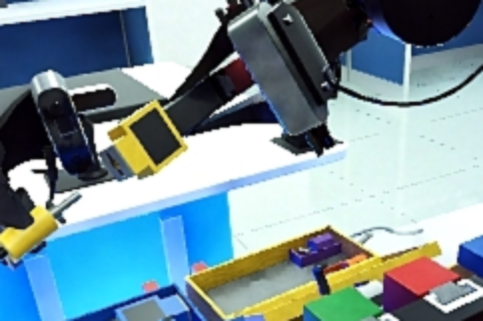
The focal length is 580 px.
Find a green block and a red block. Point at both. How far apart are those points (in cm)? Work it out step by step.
Green block: at (338, 306), depth ≈ 24.2 cm
Red block: at (406, 286), depth ≈ 25.2 cm
Difference across the image ≈ 3.2 cm
Depth difference = 25.2 − 24.2 = 1.0 cm
Distance = √(difference across the image² + depth difference²) = √(3.2² + 1.0²) = 3.4 cm
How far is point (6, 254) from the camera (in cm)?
35.5
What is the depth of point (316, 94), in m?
0.347
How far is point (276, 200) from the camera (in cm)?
241.3
